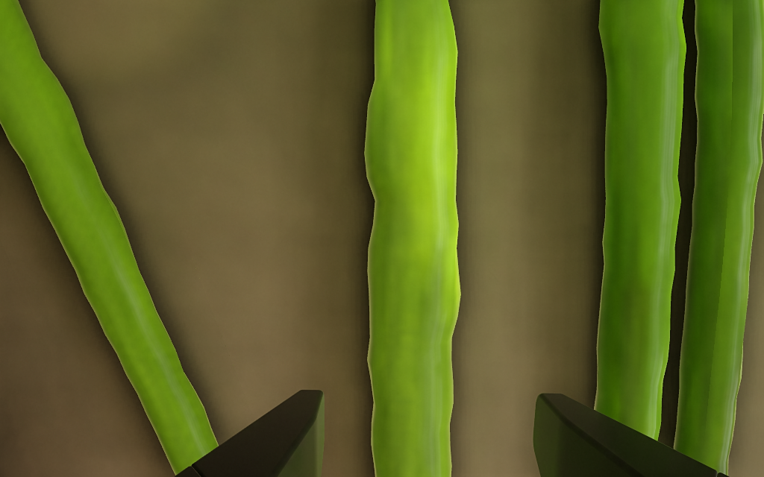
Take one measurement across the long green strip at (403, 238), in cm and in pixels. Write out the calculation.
Actual size ≈ 2.0 cm
Opposite edges: (370, 239), (457, 237)
Size in pixels = √((457 - 370)² + (239 - 237)²) = 87 px
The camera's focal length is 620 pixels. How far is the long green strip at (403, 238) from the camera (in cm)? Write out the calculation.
Depth = focal length × actual size / size in pixels = 620 × 2.0 / 87 = 14.3 cm
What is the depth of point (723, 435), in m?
0.149
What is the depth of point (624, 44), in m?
0.137
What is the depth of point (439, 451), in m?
0.146
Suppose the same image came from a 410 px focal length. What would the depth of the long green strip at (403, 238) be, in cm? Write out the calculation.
Depth = focal length × actual size / size in pixels = 410 × 2.0 / 87 = 9.4 cm
